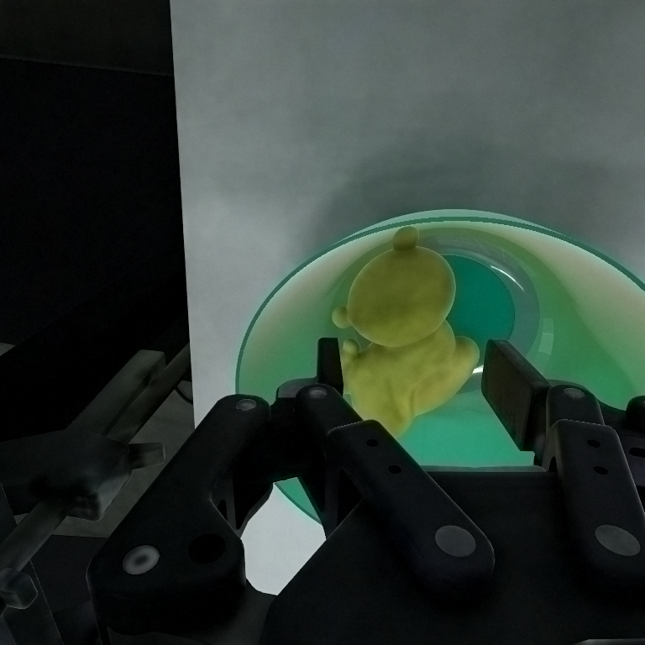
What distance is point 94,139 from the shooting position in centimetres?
72.7

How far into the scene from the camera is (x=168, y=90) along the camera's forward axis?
2.194ft

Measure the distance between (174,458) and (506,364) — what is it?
4.10 inches

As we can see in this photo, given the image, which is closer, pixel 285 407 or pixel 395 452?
pixel 395 452

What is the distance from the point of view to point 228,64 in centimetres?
20.4

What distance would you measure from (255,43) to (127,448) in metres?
0.236

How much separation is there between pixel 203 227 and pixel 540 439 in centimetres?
18.5

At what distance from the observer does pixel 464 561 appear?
0.068m

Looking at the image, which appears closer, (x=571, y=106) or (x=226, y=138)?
(x=571, y=106)

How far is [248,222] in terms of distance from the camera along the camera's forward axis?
0.778ft

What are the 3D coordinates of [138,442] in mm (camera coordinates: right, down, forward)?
(-522, 341, 1348)

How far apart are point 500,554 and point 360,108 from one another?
178 mm

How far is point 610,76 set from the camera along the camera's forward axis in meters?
0.177

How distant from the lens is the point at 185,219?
244mm

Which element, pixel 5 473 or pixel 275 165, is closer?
pixel 275 165

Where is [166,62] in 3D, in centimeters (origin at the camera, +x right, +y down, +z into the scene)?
(-27.6, -46.0, 83.8)

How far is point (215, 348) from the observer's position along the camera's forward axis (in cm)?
28.0
